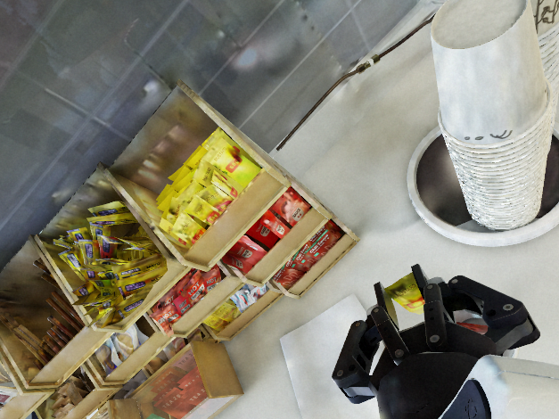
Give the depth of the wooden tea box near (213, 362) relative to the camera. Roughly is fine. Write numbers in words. Twenty-six inches.
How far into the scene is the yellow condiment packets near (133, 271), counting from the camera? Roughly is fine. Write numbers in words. Seventeen inches.
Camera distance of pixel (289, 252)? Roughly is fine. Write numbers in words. Twenty-two inches.
